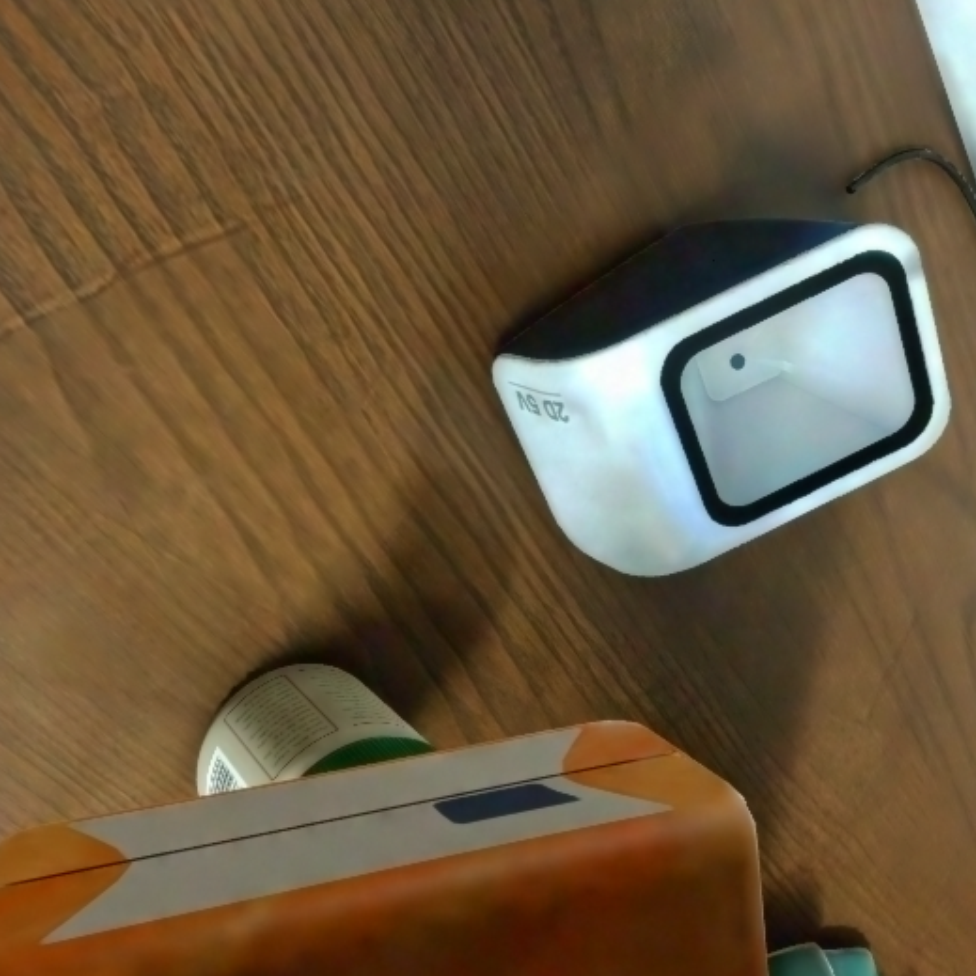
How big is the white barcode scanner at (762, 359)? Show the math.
True size ≈ 14.0 cm
Edges: (534, 471), (924, 280)
Apparent size = √((924 − 534)² + (471 − 280)²) = 434 px
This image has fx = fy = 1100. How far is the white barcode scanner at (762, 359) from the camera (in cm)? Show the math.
Depth = focal length × true size / apparent size = 1100 × 14.0 / 434 = 35.5 cm
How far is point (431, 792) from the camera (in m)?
0.08
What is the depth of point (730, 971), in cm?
7.5
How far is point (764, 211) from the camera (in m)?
0.43
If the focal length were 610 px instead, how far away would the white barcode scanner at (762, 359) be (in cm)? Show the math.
Depth = focal length × true size / apparent size = 610 × 14.0 / 434 = 19.7 cm
